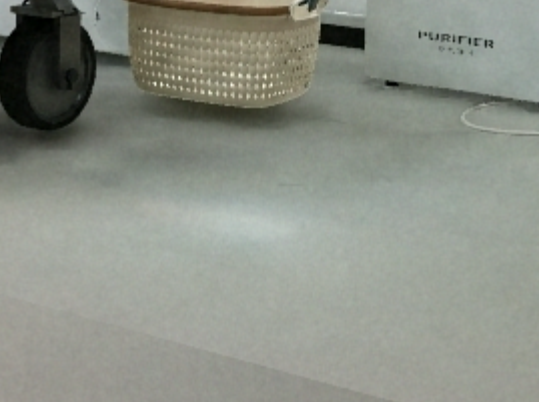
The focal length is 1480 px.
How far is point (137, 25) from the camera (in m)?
2.209
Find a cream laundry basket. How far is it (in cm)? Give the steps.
Location: (227, 25)
Edge pixels: (128, 32), (316, 53)
Size in pixels = √((316 − 128)² + (53 − 32)²) = 189 px
True size ≈ 28.4 cm
Distance from the camera = focal length × true size / size in pixels = 1480 × 28.4 / 189 = 222.4 cm
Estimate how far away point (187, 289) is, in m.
1.438
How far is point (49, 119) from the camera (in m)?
2.056
